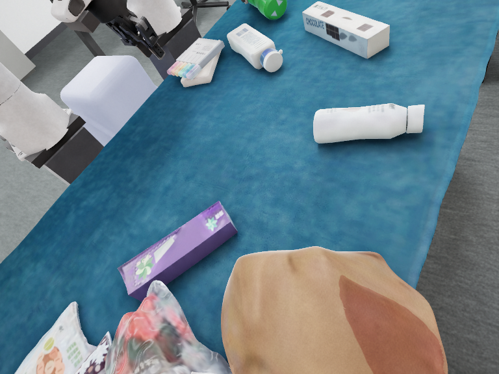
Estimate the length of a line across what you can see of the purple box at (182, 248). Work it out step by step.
Actual size ~ 18.4 cm
Opposite edges: (126, 286), (230, 217)
Apparent size = sqrt((230 - 126)**2 + (286 - 217)**2) = 125 px
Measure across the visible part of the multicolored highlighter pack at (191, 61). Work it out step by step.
Actual size ~ 13.9 cm
Opposite edges: (177, 76), (214, 39)
Apparent size = sqrt((214 - 177)**2 + (76 - 39)**2) = 52 px
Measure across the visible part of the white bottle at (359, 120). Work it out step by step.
Actual size ~ 4.9 cm
Opposite edges: (359, 107), (361, 138)
Apparent size = sqrt((361 - 359)**2 + (138 - 107)**2) = 31 px
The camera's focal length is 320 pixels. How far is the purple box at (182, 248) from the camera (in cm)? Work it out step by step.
Depth = focal length * actual size / apparent size = 320 * 18.4 / 125 = 47.1 cm
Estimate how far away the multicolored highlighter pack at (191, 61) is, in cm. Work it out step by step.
Depth = focal length * actual size / apparent size = 320 * 13.9 / 52 = 85.5 cm
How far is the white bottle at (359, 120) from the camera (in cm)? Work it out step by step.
Depth = focal length * actual size / apparent size = 320 * 4.9 / 31 = 50.6 cm
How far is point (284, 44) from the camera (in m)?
0.764
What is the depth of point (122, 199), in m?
0.638
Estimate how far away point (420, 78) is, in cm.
55.7
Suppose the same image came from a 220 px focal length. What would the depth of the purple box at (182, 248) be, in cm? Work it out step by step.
Depth = focal length * actual size / apparent size = 220 * 18.4 / 125 = 32.4 cm
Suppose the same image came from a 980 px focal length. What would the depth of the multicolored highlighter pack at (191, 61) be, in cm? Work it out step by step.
Depth = focal length * actual size / apparent size = 980 * 13.9 / 52 = 262.0 cm
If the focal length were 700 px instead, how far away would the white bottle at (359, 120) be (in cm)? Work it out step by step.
Depth = focal length * actual size / apparent size = 700 * 4.9 / 31 = 110.6 cm
